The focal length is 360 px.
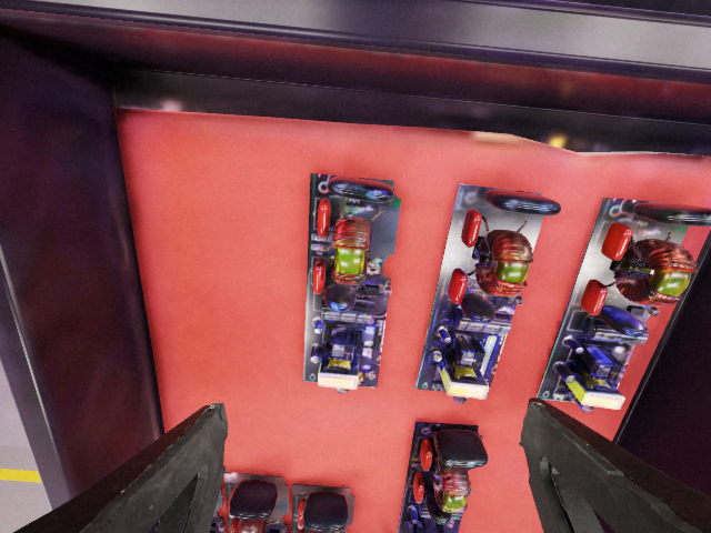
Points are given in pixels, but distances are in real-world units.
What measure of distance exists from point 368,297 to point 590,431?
0.646 ft

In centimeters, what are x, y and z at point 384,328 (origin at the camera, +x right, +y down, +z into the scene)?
(2.3, 4.9, 28.3)

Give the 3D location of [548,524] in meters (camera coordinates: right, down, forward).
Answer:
(0.044, 0.059, 0.081)

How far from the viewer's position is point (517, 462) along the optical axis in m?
0.333

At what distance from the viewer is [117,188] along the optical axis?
253 mm

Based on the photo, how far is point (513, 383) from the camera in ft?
0.984

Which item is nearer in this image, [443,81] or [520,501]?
[443,81]

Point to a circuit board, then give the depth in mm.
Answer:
(611, 302), 265 mm

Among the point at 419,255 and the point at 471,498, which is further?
the point at 471,498

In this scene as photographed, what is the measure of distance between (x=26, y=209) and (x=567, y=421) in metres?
0.255

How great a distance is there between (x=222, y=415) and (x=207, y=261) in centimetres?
19.1

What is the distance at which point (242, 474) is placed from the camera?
1.118 feet

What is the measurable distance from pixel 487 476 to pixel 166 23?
1.352ft

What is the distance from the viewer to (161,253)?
0.263 m

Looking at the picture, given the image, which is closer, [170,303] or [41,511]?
[170,303]

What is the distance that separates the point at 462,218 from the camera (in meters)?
0.245

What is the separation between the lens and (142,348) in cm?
30.4

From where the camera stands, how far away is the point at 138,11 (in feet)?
0.457
